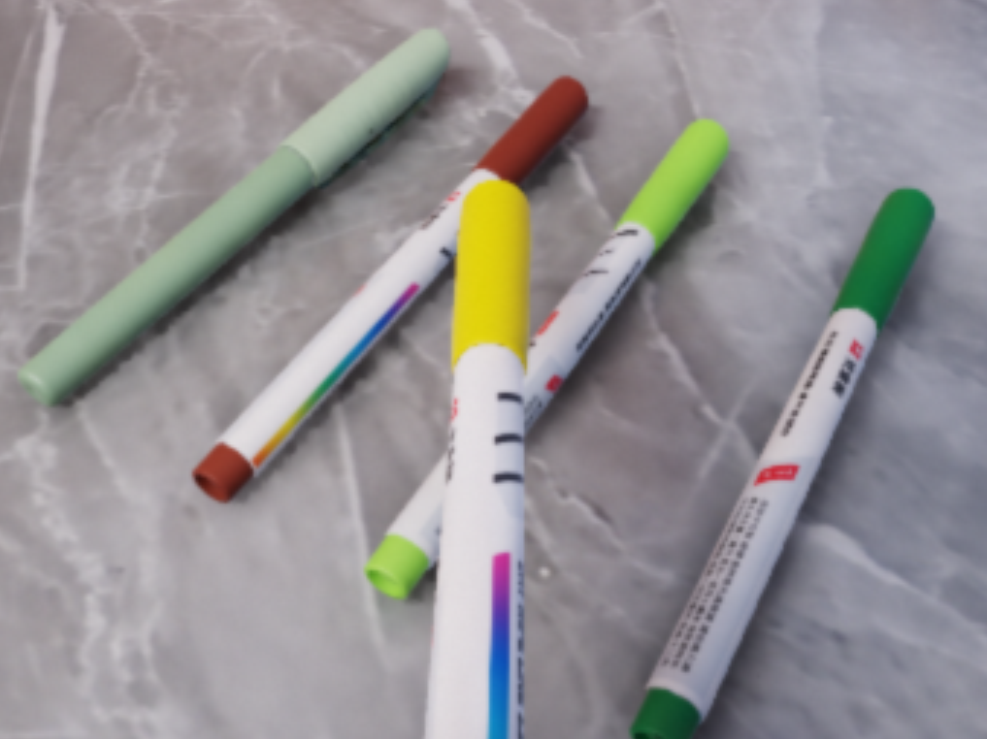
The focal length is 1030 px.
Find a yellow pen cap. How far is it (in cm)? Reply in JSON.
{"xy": [496, 312], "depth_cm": 14.8}
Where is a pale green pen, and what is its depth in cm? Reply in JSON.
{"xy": [173, 283], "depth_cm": 22.1}
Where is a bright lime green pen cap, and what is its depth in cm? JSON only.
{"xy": [674, 176], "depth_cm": 23.8}
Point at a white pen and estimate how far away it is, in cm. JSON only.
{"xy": [752, 519], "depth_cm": 17.7}
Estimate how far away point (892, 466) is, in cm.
19.7
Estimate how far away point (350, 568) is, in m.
0.18
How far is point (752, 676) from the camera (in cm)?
16.8
